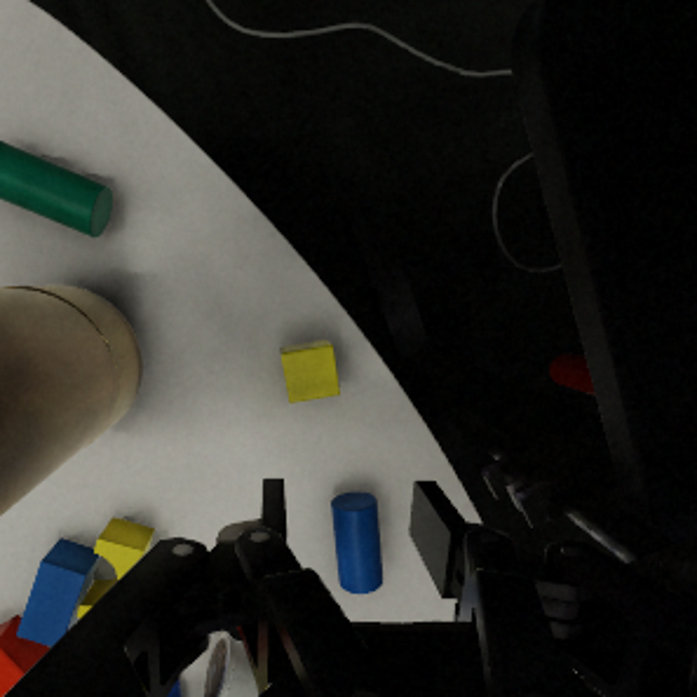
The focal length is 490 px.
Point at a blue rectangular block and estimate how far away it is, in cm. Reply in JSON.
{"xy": [62, 573], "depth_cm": 30.9}
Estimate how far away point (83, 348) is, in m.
0.228
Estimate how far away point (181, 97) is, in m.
0.881
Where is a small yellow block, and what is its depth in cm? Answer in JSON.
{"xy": [301, 379], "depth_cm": 28.3}
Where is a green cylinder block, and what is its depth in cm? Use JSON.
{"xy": [73, 193], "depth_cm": 25.6}
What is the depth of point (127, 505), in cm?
33.1
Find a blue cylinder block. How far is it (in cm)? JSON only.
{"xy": [362, 517], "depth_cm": 30.7}
